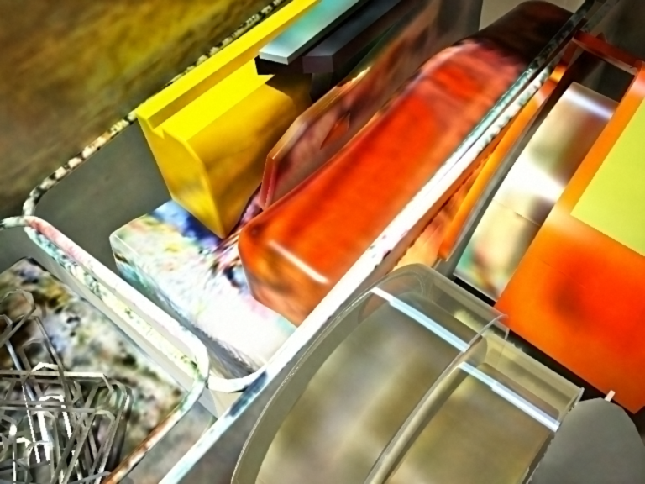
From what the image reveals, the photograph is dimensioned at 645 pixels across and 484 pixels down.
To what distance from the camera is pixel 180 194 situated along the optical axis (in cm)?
17.9

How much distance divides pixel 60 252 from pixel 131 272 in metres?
0.038

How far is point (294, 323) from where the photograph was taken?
155mm

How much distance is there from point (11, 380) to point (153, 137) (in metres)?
0.064

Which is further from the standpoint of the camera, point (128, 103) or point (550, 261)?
point (128, 103)

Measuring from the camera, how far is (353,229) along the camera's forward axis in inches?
5.79

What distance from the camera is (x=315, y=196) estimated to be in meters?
0.152

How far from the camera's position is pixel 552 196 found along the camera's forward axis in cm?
12.8

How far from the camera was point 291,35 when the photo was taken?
0.155 meters

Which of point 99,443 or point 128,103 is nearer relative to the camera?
point 99,443

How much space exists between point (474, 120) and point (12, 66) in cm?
10.3

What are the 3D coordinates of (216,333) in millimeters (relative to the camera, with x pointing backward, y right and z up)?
(-161, -26, -22)

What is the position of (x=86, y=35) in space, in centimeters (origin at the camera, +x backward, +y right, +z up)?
(-14.6, -5.2, 4.6)

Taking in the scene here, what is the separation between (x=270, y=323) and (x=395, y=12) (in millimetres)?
82

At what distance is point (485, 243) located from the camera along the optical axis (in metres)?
0.135

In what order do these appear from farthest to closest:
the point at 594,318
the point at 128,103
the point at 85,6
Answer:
1. the point at 128,103
2. the point at 85,6
3. the point at 594,318

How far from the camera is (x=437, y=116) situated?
0.526ft
